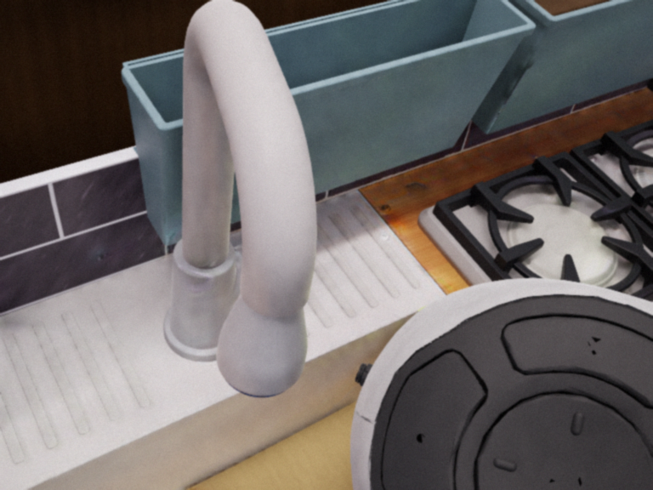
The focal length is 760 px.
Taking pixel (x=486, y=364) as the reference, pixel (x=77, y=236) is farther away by 31.2 centimetres.
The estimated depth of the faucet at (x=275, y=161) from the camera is 24.3 centimetres.
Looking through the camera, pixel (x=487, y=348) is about 14.6 centimetres away.
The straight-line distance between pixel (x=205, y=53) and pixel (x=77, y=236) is 21.7 centimetres.
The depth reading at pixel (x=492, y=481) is 13.9 centimetres.
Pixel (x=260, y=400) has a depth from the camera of 48.0 centimetres.
